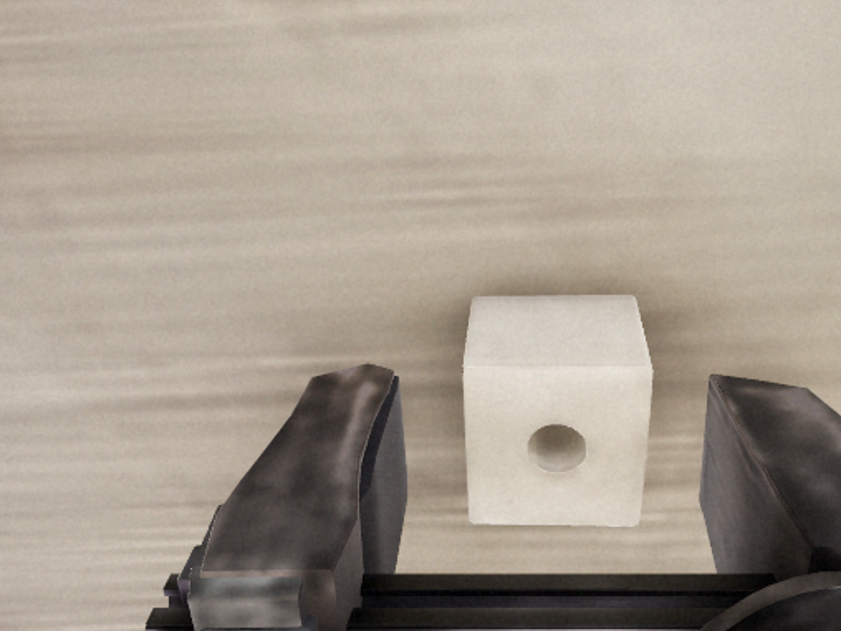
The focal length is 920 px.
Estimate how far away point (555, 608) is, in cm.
10.7
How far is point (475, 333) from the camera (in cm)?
14.8
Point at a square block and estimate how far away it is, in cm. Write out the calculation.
Position in the image: (567, 461)
Edges: (557, 294), (557, 525)
Apparent size = 525 - 294 = 231 px
True size ≈ 4.0 cm
Depth = focal length × true size / apparent size = 920 × 4.0 / 231 = 15.9 cm
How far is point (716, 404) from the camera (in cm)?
13.6
